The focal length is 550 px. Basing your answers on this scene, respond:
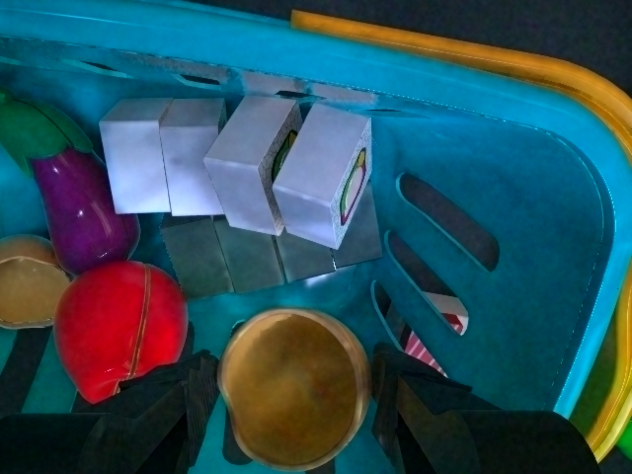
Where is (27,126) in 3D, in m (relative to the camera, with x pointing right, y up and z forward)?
(-0.110, 0.042, 0.209)

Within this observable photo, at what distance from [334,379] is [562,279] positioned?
0.075 metres

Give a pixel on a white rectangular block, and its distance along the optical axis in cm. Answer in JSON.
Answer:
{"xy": [124, 145], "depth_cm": 20.4}

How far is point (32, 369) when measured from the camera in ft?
0.950

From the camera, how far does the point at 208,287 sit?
9.26 inches

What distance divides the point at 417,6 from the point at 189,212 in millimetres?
130

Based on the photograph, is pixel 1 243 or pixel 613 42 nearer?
pixel 1 243

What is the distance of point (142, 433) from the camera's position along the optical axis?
4.34 inches

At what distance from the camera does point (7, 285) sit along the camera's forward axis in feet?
0.834

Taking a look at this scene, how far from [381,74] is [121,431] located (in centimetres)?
8.5

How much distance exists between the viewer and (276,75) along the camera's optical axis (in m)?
0.115

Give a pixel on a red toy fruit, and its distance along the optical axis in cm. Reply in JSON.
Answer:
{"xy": [88, 327], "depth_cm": 20.4}

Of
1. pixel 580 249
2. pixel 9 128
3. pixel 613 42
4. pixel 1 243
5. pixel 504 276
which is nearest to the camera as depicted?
pixel 580 249

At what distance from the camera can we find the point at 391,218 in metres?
0.263

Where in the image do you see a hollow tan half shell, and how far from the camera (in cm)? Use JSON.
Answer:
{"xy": [293, 354], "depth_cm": 17.6}

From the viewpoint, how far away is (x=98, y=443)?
0.092m

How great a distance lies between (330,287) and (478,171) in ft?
0.387

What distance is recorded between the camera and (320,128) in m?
0.191

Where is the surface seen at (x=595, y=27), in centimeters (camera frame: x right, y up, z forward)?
(12.6, 9.4, 24.8)

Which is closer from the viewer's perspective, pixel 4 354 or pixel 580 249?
pixel 580 249
